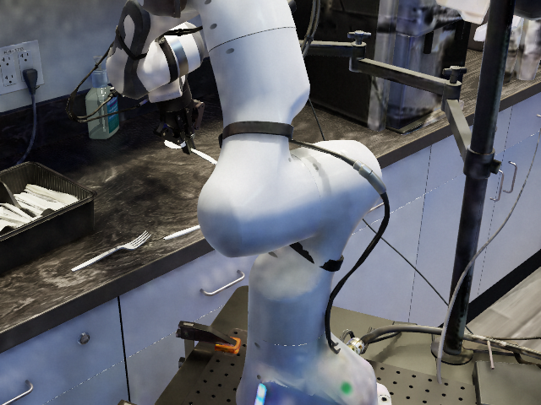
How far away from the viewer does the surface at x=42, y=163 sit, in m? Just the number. 1.69
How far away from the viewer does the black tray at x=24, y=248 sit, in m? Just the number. 1.32
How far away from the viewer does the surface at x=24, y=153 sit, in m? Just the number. 1.74
